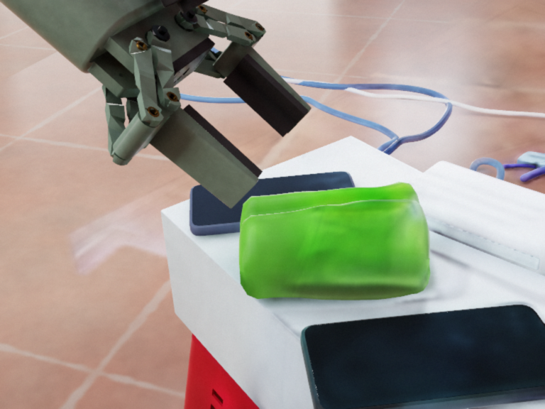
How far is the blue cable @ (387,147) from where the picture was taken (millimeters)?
1458 millimetres.

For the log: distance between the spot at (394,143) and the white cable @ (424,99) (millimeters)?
302 millimetres.

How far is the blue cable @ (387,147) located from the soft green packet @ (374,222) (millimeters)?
991 millimetres.

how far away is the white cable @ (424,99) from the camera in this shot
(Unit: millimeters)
1675 millimetres.

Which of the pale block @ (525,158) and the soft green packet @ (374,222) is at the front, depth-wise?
The soft green packet.

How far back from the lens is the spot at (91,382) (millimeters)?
898 millimetres.

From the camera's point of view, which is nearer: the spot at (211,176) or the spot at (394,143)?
The spot at (211,176).

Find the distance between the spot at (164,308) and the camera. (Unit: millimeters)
1027 millimetres.

